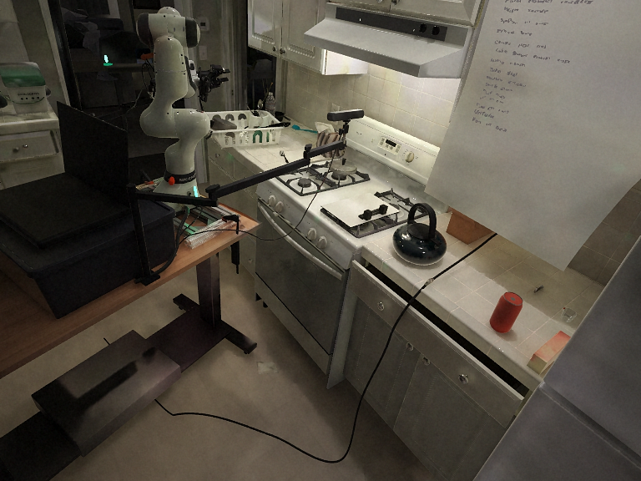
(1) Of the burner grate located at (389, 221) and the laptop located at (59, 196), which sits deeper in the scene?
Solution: Looking at the burner grate located at (389, 221) and the laptop located at (59, 196), the one further back is the burner grate.
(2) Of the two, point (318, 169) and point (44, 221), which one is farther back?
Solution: Of point (318, 169) and point (44, 221), the one sitting further away is point (318, 169).
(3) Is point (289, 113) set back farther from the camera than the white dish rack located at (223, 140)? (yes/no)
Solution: yes
